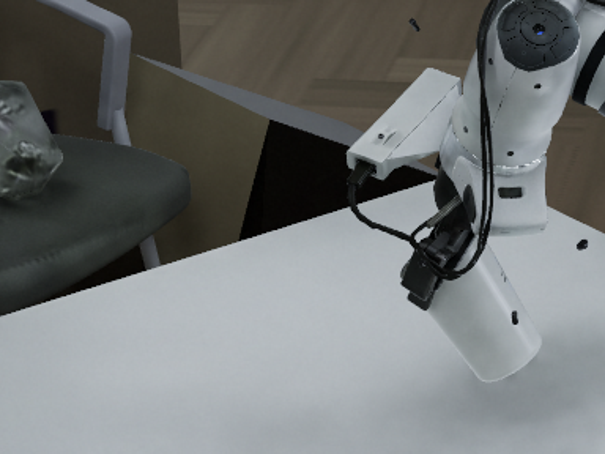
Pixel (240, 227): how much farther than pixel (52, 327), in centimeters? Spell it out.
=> One hundred twenty-four centimetres
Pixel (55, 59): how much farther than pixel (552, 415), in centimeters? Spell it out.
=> One hundred seventy-eight centimetres
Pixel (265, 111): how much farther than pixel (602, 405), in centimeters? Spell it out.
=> One hundred fifty-two centimetres
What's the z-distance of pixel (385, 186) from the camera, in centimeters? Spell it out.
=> Four hundred twenty-one centimetres
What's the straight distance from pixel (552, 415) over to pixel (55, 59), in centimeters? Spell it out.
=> One hundred ninety-three centimetres
